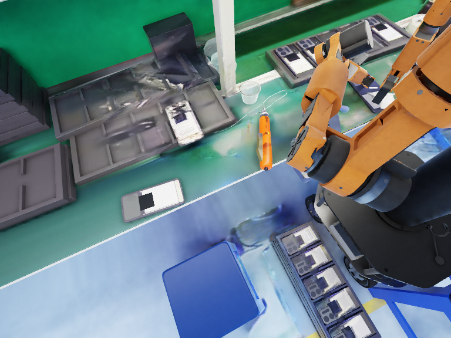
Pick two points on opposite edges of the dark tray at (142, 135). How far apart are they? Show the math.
True size ≈ 48.8 cm
Edge pixels: (72, 161), (224, 100)
Apparent size = √((224 − 72)² + (161 − 100)²) = 164 px
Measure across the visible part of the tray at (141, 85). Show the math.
True size ≈ 48.8 cm
Edge pixels: (52, 121), (190, 63)
Apparent size = √((190 − 52)² + (121 − 63)²) = 150 px
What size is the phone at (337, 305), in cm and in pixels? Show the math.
True size ≈ 16.6 cm
Edge pixels: (319, 315), (354, 296)
Apparent size = √((354 − 319)² + (315 − 296)²) = 40 px
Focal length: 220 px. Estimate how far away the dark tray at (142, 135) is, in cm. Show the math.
Depth = focal length × true size / apparent size = 220 × 48.8 / 164 = 65.5 cm
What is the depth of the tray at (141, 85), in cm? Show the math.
Depth = focal length × true size / apparent size = 220 × 48.8 / 150 = 71.6 cm
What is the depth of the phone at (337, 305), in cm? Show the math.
Depth = focal length × true size / apparent size = 220 × 16.6 / 40 = 91.3 cm
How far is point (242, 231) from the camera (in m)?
1.229
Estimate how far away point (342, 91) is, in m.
0.338
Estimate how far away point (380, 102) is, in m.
0.664
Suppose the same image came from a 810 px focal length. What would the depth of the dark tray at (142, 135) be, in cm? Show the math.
Depth = focal length × true size / apparent size = 810 × 48.8 / 164 = 241.0 cm
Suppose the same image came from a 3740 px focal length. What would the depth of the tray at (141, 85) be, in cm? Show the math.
Depth = focal length × true size / apparent size = 3740 × 48.8 / 150 = 1216.7 cm
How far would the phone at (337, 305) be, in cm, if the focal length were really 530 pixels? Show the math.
Depth = focal length × true size / apparent size = 530 × 16.6 / 40 = 219.9 cm
